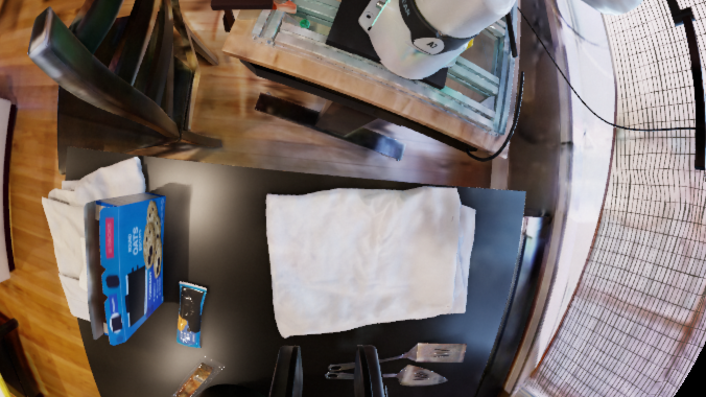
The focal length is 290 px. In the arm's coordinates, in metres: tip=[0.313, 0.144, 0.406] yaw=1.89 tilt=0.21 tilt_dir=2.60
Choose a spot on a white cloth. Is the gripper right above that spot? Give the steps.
White cloth: at (366, 259)
Where the gripper would land: (293, 212)
Error right in the picture ≈ 0.120 m
Error up in the picture ≈ -0.085 m
Picture right, in the arm's axes = (cos(yaw), sin(yaw)) = (cos(1.89), sin(1.89)) = (-0.314, 0.949)
Picture up, in the arm's axes = (-sin(yaw), cos(yaw)) = (-0.949, -0.314)
Move = error right × picture right + error up × picture up = 0.120 × (-0.314, 0.949) + (-0.085) × (-0.949, -0.314) = (0.043, 0.141) m
Goal = tip + move = (0.313, 0.144) + (0.043, 0.141) = (0.356, 0.285) m
Distance to move = √(0.043² + 0.141²) = 0.147 m
Lined up (within 0.02 m)? 0.147 ≥ 0.02, so no
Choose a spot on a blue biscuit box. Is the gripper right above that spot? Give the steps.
Blue biscuit box: at (122, 303)
Where the gripper would land: (293, 212)
Error right in the picture ≈ -0.236 m
Error up in the picture ≈ -0.109 m
Picture right, in the arm's axes = (cos(yaw), sin(yaw)) = (cos(1.89), sin(1.89)) = (-0.314, 0.949)
Picture up, in the arm's axes = (-sin(yaw), cos(yaw)) = (-0.949, -0.314)
Move = error right × picture right + error up × picture up = -0.236 × (-0.314, 0.949) + (-0.109) × (-0.949, -0.314) = (0.178, -0.190) m
Goal = tip + move = (0.313, 0.144) + (0.178, -0.190) = (0.491, -0.046) m
Distance to move = √(0.178² + (-0.190)²) = 0.260 m
Lined up (within 0.02 m)? 0.260 ≥ 0.02, so no
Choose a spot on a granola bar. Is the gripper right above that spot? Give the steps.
Granola bar: at (193, 317)
Where the gripper would land: (293, 212)
Error right in the picture ≈ -0.180 m
Error up in the picture ≈ -0.190 m
Picture right, in the arm's axes = (cos(yaw), sin(yaw)) = (cos(1.89), sin(1.89)) = (-0.314, 0.949)
Picture up, in the arm's axes = (-sin(yaw), cos(yaw)) = (-0.949, -0.314)
Move = error right × picture right + error up × picture up = -0.180 × (-0.314, 0.949) + (-0.190) × (-0.949, -0.314) = (0.237, -0.111) m
Goal = tip + move = (0.313, 0.144) + (0.237, -0.111) = (0.550, 0.033) m
Distance to move = √(0.237² + (-0.111)²) = 0.262 m
Lined up (within 0.02 m)? 0.262 ≥ 0.02, so no
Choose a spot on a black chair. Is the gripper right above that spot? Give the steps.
Black chair: at (100, 72)
Where the gripper would land: (293, 212)
Error right in the picture ≈ -0.249 m
Error up in the picture ≈ 0.184 m
Picture right, in the arm's axes = (cos(yaw), sin(yaw)) = (cos(1.89), sin(1.89)) = (-0.314, 0.949)
Picture up, in the arm's axes = (-sin(yaw), cos(yaw)) = (-0.949, -0.314)
Move = error right × picture right + error up × picture up = -0.249 × (-0.314, 0.949) + 0.184 × (-0.949, -0.314) = (-0.096, -0.294) m
Goal = tip + move = (0.313, 0.144) + (-0.096, -0.294) = (0.217, -0.150) m
Distance to move = √((-0.096)² + (-0.294)²) = 0.309 m
Lined up (within 0.02 m)? 0.309 ≥ 0.02, so no
